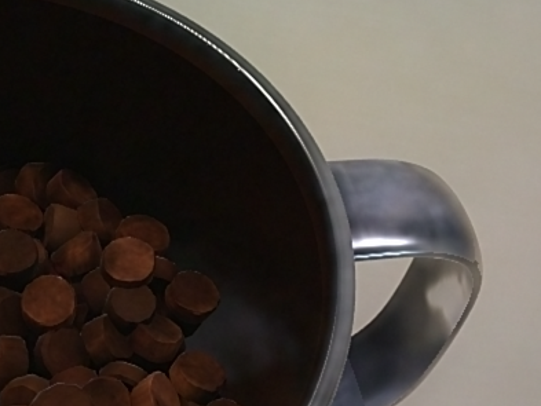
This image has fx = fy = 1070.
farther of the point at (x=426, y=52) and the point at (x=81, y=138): the point at (x=426, y=52)
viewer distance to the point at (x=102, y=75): 14.3 centimeters
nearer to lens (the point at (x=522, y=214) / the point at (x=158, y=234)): the point at (x=158, y=234)
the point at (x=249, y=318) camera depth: 14.8 centimeters
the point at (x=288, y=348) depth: 13.1 centimeters
